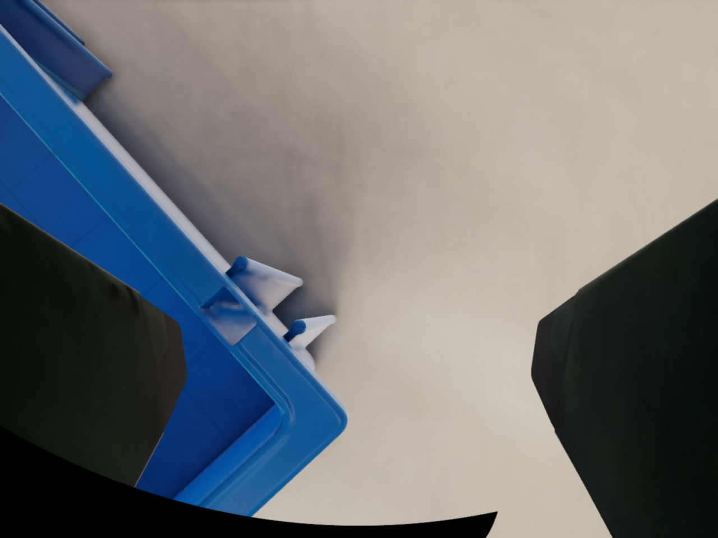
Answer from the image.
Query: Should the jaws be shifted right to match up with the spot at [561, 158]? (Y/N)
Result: Y
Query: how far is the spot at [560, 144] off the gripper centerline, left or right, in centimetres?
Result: right by 8.2
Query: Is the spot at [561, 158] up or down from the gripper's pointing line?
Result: down
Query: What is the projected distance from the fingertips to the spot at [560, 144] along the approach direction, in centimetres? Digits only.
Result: 15.0
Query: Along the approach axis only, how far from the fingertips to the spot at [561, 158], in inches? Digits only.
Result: 5.8
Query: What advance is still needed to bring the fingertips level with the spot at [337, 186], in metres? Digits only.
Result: 0.144
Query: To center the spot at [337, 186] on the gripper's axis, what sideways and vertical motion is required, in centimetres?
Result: left by 0.8; down by 2.4
